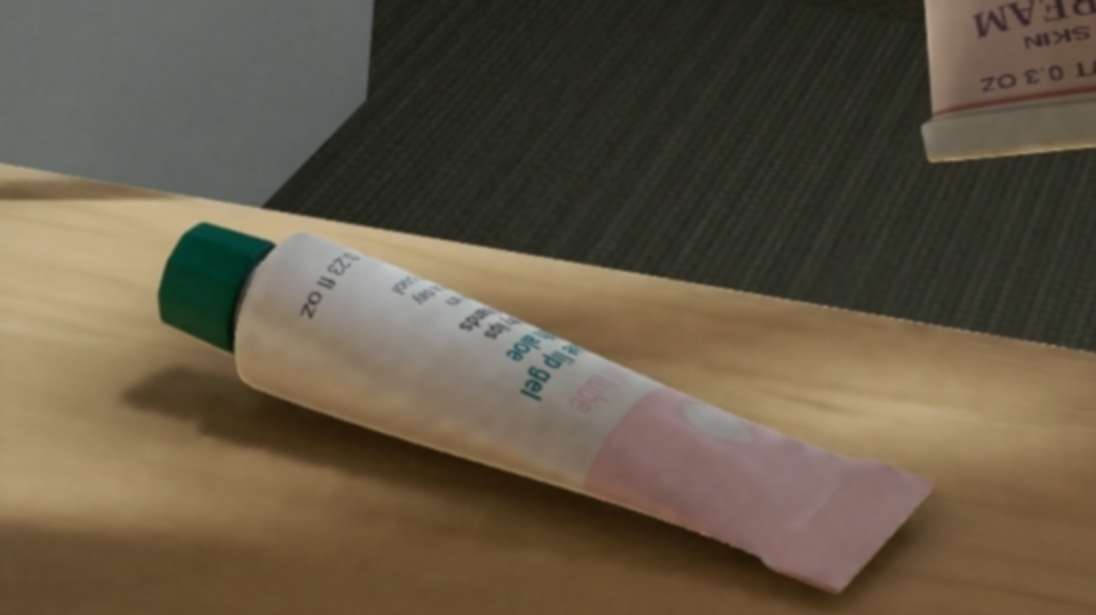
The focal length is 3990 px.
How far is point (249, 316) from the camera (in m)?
0.362
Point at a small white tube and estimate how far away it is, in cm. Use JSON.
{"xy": [367, 308], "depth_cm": 36.0}
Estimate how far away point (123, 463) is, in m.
0.355
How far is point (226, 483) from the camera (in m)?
0.354
